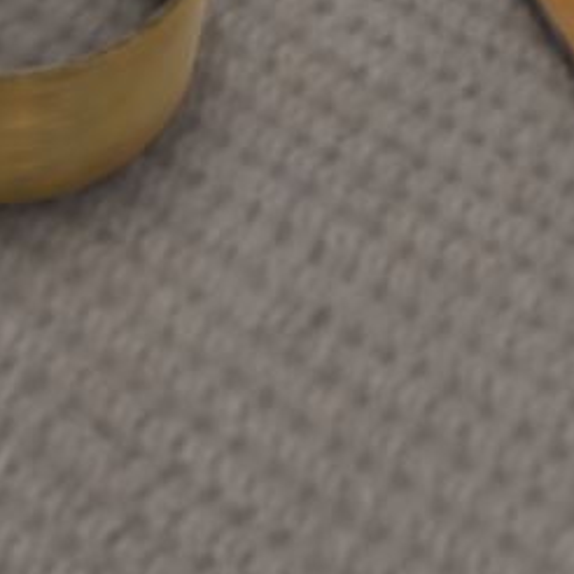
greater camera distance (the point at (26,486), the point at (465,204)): The point at (465,204)
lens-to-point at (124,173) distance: 0.270 m
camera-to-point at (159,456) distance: 0.250 m
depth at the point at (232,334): 0.261 m
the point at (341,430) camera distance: 0.258 m
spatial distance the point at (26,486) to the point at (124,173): 0.070 m
